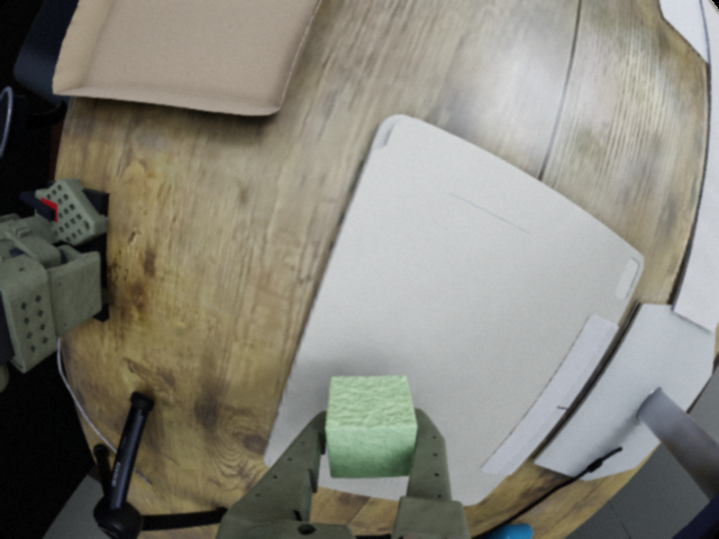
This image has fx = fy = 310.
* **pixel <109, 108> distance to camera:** 142 millimetres.
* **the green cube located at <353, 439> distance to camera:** 101 millimetres.
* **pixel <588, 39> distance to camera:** 127 millimetres.
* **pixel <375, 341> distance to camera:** 174 millimetres.
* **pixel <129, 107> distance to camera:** 143 millimetres.
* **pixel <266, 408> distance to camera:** 205 millimetres.
